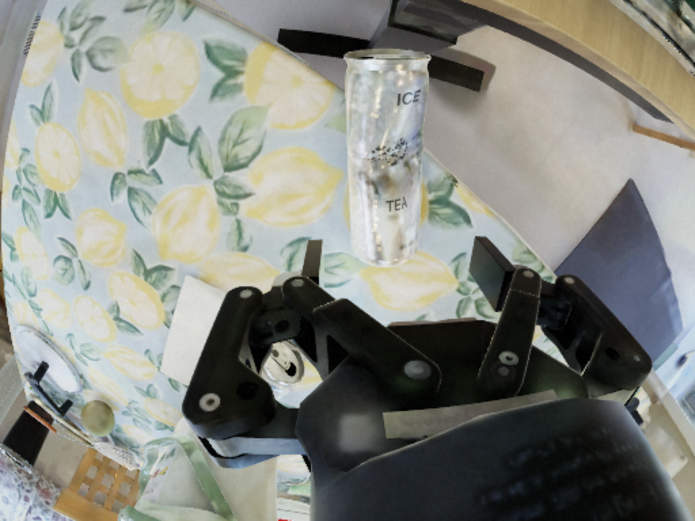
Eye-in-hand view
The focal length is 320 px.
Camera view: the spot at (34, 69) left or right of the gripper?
left
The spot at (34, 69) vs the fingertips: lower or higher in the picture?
Higher
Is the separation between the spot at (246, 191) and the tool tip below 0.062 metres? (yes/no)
No
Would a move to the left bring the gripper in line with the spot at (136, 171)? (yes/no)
Yes
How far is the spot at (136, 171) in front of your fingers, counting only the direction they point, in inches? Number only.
4.1
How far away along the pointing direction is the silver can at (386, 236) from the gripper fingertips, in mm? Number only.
49
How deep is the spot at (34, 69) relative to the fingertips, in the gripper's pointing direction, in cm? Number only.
10.1
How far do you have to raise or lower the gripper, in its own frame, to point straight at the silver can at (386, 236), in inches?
down 0.7
